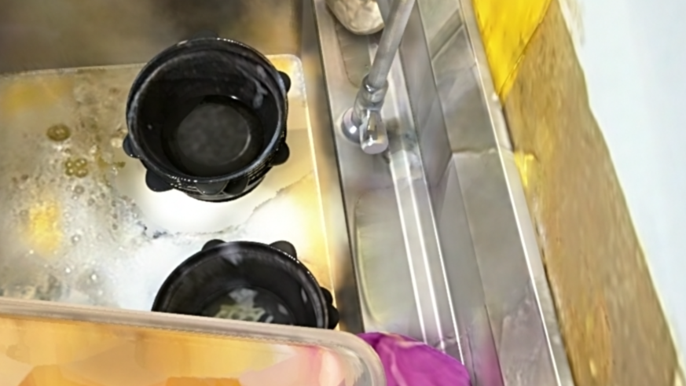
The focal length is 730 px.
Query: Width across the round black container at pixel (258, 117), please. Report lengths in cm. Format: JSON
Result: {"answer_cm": 19.6}
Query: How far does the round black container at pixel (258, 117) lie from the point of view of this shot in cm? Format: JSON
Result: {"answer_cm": 95.8}
